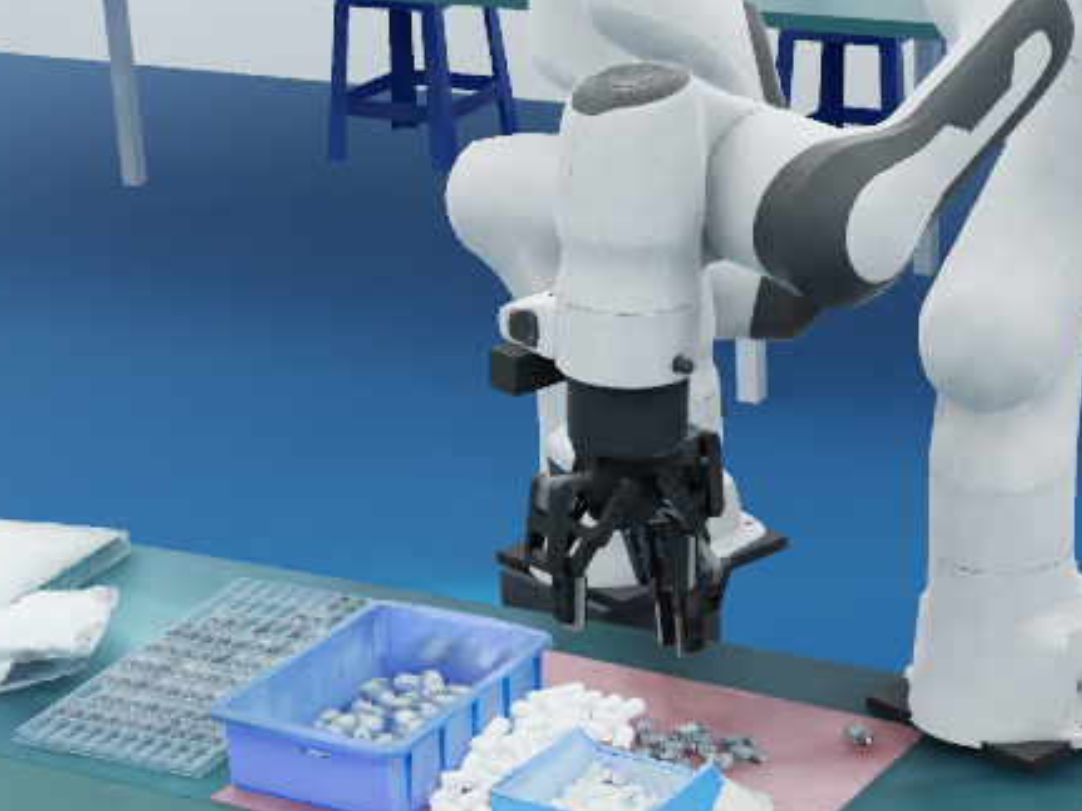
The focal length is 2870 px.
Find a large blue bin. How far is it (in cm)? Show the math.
Location: (360, 651)
Edge pixels: (261, 793), (522, 625)
Span in the image = sqrt((522 - 261)^2 + (793 - 625)^2) = 310 px
Real span: about 25.6 cm
Distance = focal length * real span / span in the image = 2870 * 25.6 / 310 = 237.0 cm
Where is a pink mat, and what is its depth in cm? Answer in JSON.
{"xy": [799, 774], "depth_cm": 219.2}
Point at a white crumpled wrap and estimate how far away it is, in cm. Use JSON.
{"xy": [6, 641], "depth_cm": 238.7}
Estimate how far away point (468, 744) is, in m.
2.202
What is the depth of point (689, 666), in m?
2.384
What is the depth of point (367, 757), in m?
2.121
